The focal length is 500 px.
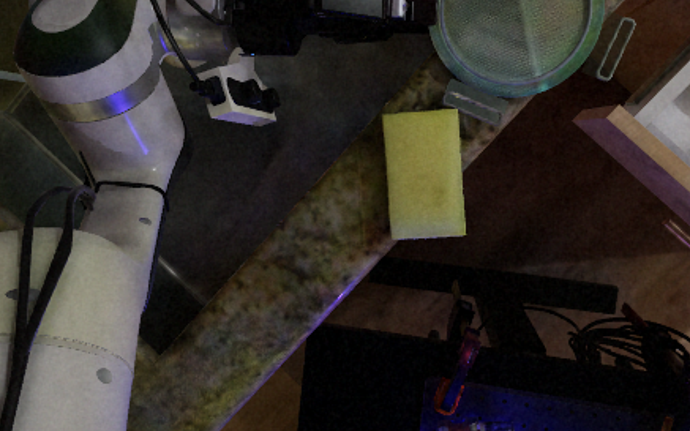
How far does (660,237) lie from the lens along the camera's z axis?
1.236 meters

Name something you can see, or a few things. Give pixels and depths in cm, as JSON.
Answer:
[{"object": "open drawer", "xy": [662, 163], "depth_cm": 46.9}, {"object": "yellow sponge", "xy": [417, 191], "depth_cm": 44.9}]

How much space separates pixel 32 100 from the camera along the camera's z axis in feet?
2.272

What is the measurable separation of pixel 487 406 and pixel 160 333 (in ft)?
1.265

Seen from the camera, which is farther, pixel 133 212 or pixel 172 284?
pixel 172 284

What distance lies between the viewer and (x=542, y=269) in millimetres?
1296

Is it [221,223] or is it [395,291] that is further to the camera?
[395,291]

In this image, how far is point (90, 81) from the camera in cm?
37.4

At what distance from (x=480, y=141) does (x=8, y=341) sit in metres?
0.373

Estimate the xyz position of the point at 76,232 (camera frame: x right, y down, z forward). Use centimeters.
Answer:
(-14.8, 0.8, 28.8)

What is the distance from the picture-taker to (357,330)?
0.628m

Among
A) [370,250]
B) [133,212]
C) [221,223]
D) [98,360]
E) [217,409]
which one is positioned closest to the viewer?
[98,360]

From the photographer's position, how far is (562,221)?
126.8cm

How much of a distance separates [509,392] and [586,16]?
419 mm

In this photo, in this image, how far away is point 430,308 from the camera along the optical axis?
1.361 meters

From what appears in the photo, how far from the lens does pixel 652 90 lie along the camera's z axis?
505mm

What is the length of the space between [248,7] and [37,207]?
237 millimetres

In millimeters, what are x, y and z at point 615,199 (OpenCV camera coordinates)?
(684, -42, 1239)
